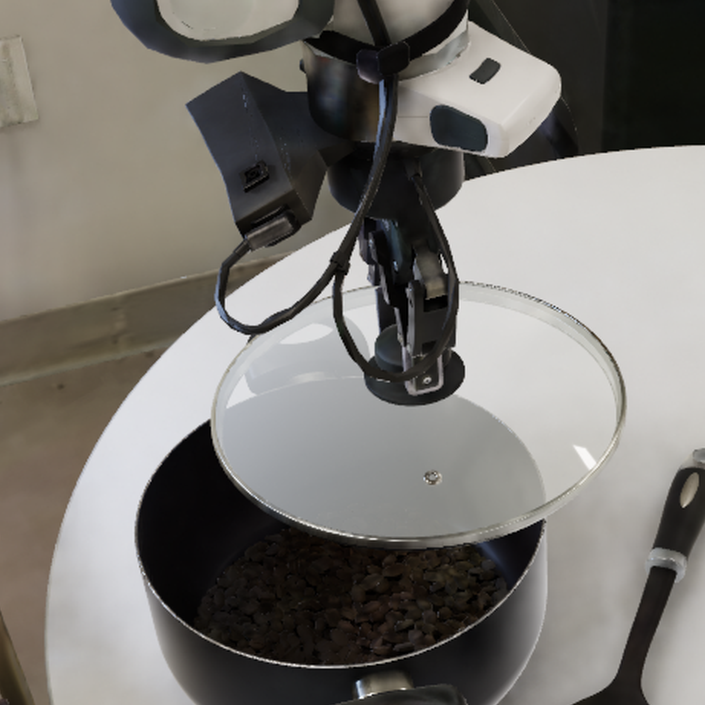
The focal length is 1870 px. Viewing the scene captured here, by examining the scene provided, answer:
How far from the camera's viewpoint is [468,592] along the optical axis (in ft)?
3.842

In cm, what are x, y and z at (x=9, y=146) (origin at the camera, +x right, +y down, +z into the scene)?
(-43.2, -26.1, 235.4)

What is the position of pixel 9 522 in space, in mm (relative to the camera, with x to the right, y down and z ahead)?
(-430, 213, 2341)

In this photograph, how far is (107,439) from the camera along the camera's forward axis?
4.345 feet

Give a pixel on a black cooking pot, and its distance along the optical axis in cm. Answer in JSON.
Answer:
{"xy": [228, 682], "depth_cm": 103.8}

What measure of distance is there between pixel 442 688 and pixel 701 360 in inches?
17.38

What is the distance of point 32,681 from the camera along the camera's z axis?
2130 mm

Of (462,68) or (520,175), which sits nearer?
(462,68)

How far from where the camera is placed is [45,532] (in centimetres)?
232.0

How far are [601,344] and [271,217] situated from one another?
0.300 m

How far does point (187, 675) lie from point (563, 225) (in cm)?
56.5

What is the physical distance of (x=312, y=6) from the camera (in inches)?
35.42

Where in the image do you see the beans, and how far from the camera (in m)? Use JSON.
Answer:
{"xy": [277, 566], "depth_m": 1.193}

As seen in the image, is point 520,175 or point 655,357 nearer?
point 655,357

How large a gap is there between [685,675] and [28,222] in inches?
58.88

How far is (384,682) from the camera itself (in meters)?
1.000

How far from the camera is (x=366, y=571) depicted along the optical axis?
1191 millimetres

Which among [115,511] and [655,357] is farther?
[655,357]

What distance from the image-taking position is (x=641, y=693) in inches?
42.38
